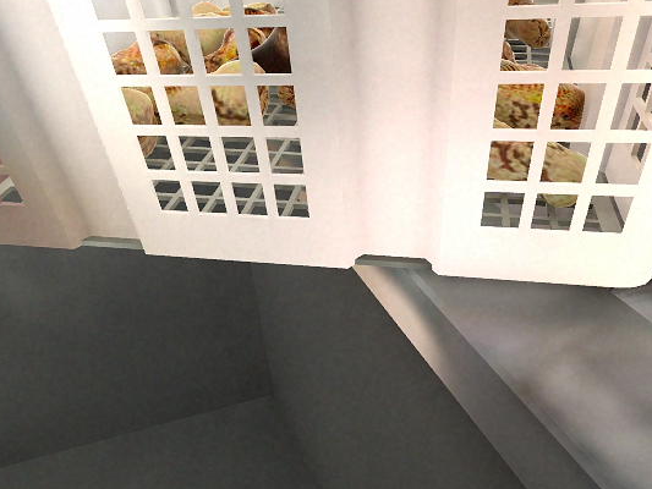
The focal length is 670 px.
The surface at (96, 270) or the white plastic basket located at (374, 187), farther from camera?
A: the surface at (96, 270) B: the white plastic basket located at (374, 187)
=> A: the surface at (96, 270)
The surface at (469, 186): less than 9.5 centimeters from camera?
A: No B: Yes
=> A: No
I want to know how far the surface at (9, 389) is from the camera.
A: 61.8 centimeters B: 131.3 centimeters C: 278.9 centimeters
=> A: 61.8 centimeters
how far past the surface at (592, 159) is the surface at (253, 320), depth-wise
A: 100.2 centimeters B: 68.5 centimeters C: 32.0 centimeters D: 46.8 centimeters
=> D: 46.8 centimeters
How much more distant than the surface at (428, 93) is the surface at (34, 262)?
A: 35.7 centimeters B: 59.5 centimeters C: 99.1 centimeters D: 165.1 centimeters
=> A: 35.7 centimeters
